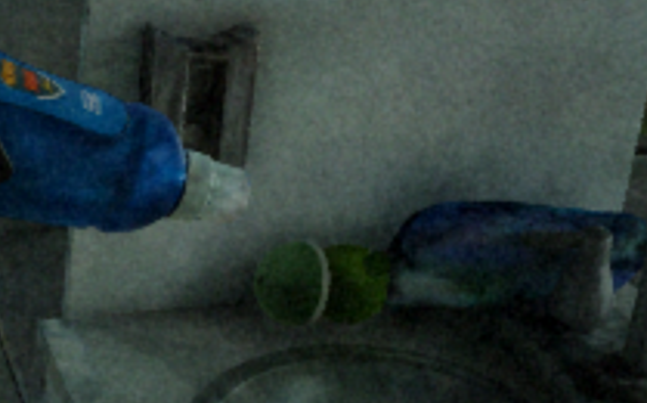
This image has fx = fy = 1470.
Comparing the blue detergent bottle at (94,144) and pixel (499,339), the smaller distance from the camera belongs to the blue detergent bottle at (94,144).
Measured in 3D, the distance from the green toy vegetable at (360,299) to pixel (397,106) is 89 millimetres.
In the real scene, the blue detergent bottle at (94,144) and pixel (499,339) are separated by 274 millimetres, point to point.
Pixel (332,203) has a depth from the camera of 684 millimetres.
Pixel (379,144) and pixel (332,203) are 35 millimetres apart.
